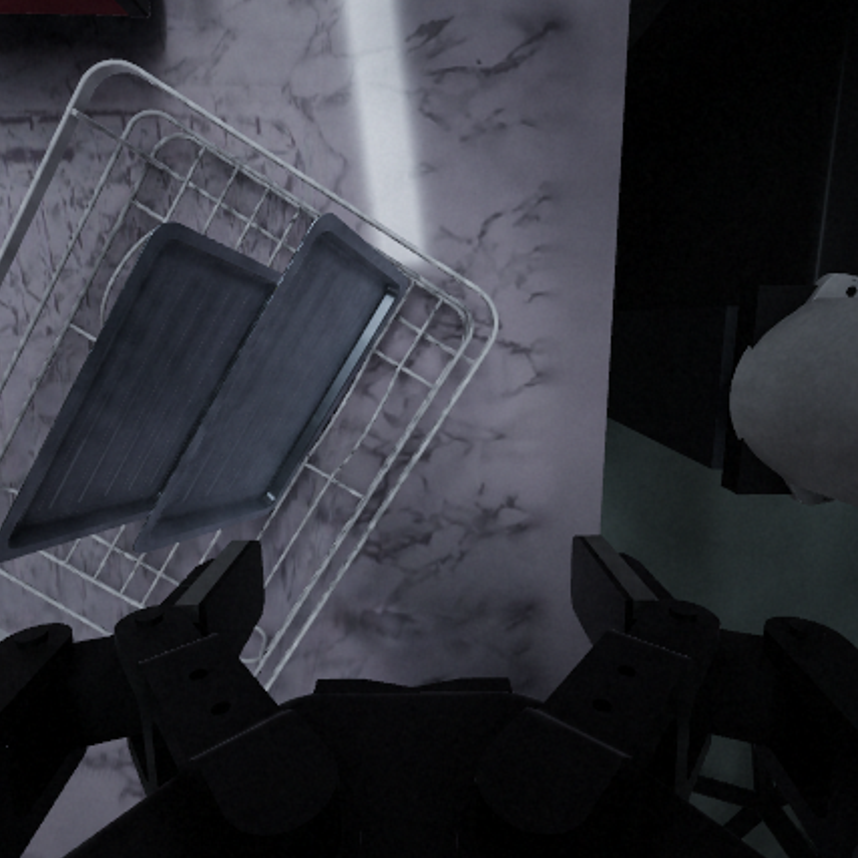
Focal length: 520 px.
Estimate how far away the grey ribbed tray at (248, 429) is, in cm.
33.9
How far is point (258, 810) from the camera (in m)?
0.051
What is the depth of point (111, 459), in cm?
35.4
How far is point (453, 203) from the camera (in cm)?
41.9
